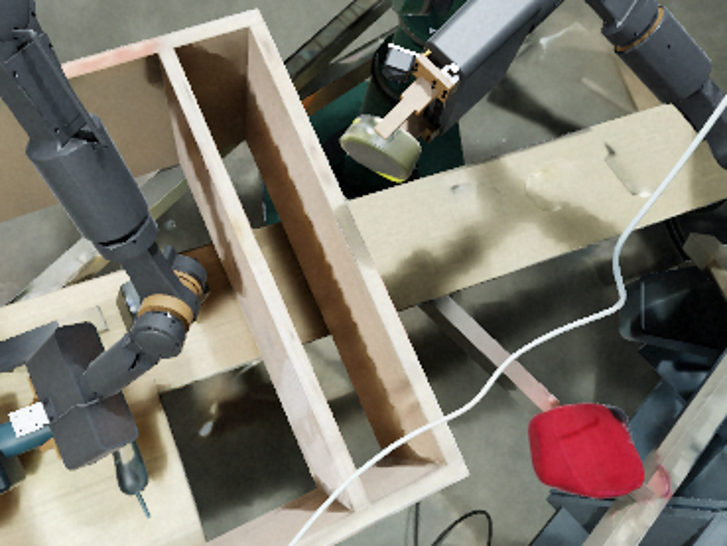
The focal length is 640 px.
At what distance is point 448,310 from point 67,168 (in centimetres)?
63.1

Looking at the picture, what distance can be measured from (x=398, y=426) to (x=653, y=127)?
0.730m

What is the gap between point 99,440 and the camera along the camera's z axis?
2.143 feet

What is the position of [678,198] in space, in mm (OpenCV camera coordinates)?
(530, -123, 1101)

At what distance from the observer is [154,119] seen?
2.623 feet

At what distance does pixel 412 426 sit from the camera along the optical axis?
69.8 cm

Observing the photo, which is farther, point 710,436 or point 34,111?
point 710,436

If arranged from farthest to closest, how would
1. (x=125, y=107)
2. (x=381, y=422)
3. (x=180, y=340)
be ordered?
(x=381, y=422) > (x=125, y=107) > (x=180, y=340)

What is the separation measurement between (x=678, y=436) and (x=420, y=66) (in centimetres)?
78.1

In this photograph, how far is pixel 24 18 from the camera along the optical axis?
0.434 meters

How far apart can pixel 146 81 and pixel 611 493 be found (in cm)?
83.1

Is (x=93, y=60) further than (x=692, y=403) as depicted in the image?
No

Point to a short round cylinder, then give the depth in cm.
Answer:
(359, 142), 55.4 cm

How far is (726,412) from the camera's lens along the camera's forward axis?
102.9 centimetres

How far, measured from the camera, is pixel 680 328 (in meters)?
1.321

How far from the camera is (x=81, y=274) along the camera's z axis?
0.920 meters

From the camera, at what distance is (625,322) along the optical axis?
1361mm

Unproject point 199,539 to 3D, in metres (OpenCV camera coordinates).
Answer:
(-0.213, 0.349, 0.822)
